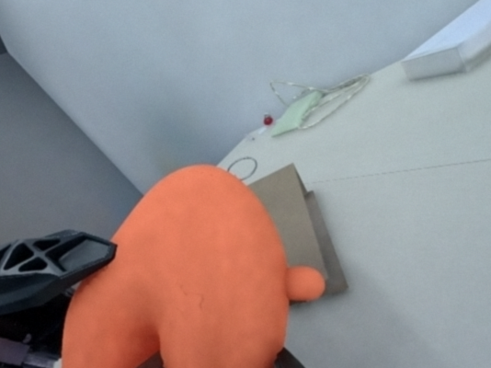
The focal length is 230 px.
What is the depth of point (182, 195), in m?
0.094
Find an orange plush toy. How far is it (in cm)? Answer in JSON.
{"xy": [216, 264], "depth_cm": 7.2}
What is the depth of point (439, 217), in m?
0.167
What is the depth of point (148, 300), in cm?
7.8
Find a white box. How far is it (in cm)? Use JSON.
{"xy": [477, 32], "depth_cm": 28.3}
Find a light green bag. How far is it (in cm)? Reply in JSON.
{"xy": [303, 108], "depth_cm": 60.7}
